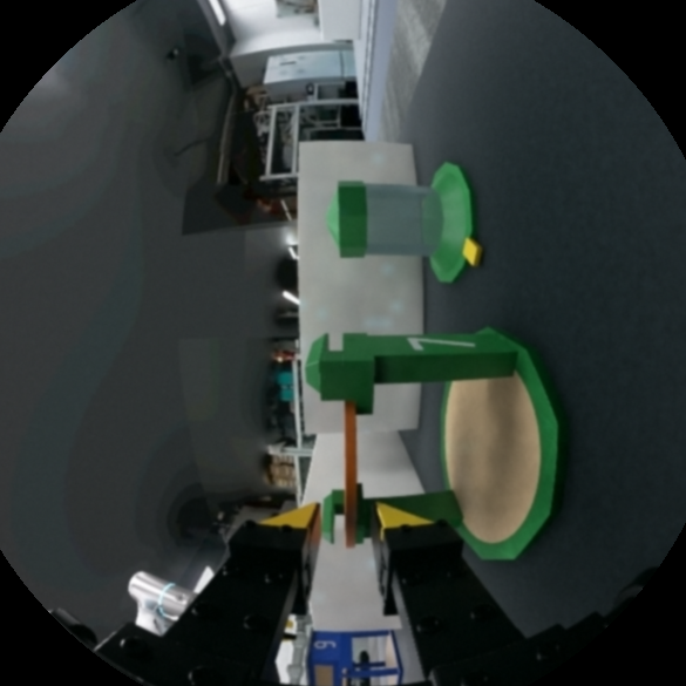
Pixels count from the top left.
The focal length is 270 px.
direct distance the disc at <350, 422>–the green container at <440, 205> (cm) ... 17.1
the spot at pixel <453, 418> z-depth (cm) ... 20.0
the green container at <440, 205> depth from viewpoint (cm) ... 18.2
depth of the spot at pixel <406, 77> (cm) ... 24.4
